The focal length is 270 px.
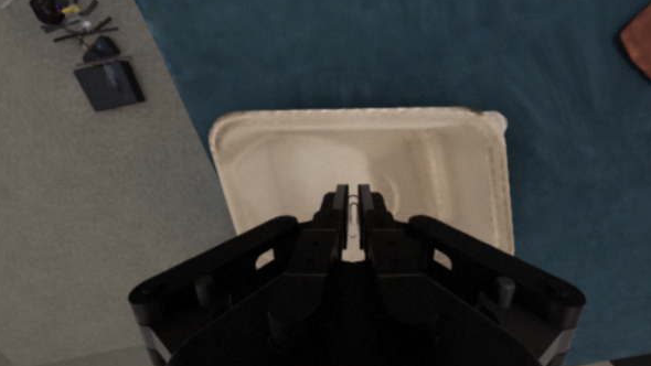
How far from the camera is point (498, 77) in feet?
0.603

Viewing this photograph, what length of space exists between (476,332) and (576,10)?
227 mm

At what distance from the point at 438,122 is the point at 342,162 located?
82mm

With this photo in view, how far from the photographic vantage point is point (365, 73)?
0.193 m

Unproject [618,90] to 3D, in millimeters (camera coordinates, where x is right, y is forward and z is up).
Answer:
(216, 177, 68)

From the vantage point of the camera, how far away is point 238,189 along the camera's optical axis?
191 millimetres

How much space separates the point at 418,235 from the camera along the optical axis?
10.4cm

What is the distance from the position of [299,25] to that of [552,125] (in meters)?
0.203

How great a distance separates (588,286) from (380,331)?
307 mm

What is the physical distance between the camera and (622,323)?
9.83 inches

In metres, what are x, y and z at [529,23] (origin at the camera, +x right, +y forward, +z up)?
(0.140, 0.170, 0.110)

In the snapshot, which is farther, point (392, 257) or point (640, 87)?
point (640, 87)

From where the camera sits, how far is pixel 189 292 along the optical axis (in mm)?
83

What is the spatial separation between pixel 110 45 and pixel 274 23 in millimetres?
1023

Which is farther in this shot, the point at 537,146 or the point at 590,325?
the point at 590,325

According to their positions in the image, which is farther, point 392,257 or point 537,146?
point 537,146

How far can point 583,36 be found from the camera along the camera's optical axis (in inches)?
6.63

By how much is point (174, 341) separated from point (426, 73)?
0.662 feet

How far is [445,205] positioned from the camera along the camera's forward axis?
22.2 centimetres

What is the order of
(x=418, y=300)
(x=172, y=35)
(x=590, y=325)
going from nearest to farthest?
(x=418, y=300)
(x=172, y=35)
(x=590, y=325)

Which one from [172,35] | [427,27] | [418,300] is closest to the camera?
[418,300]

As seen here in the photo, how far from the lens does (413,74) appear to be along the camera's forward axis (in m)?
0.190

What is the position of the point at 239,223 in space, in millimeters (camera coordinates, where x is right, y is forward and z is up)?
(-59, 196, -28)
